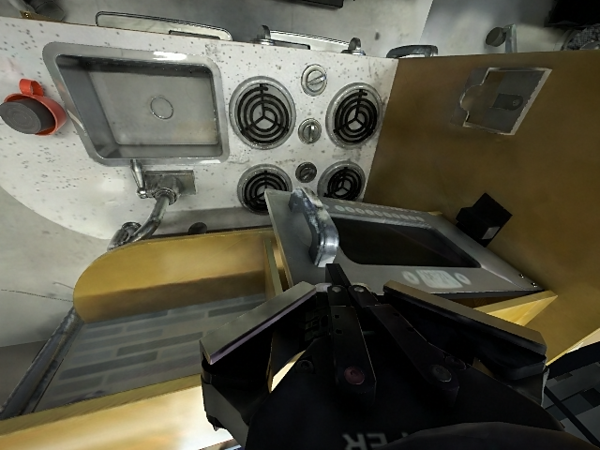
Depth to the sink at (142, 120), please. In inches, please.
Approximately 18.2 in.

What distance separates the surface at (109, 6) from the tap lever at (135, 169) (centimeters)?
Approximately 68.2 cm.

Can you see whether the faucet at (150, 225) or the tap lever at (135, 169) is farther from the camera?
The tap lever.

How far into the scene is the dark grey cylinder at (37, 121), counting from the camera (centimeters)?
Approximately 32.3 cm.

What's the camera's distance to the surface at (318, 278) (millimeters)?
Approximately 172 mm.

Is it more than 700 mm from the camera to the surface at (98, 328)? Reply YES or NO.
NO.

